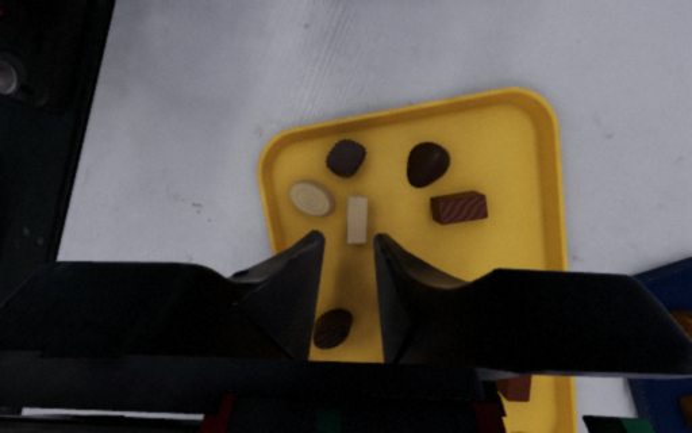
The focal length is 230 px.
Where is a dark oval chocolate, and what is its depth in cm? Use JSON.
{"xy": [329, 332], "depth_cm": 18.3}
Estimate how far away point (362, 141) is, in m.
0.182
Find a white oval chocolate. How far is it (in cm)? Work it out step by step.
Location: (323, 204)
Endpoints: (295, 181), (329, 215)
Size in pixels = √((329 − 295)² + (215 − 181)²) = 48 px
Actual size ≈ 3.7 cm
Depth = focal length × actual size ÷ size in pixels = 230 × 3.7 ÷ 48 = 17.7 cm
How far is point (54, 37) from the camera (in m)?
0.170
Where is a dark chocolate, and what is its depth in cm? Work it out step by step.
Location: (339, 158)
Endpoints: (336, 175), (354, 140)
Size in pixels = √((354 − 336)² + (175 − 140)²) = 39 px
Actual size ≈ 2.9 cm
Depth = focal length × actual size ÷ size in pixels = 230 × 2.9 ÷ 39 = 17.1 cm
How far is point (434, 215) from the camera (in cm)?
18.1
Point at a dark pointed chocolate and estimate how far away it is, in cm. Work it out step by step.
Location: (423, 173)
Endpoints: (407, 165), (450, 165)
Size in pixels = 450 − 407 = 43 px
Actual size ≈ 3.1 cm
Depth = focal length × actual size ÷ size in pixels = 230 × 3.1 ÷ 43 = 16.6 cm
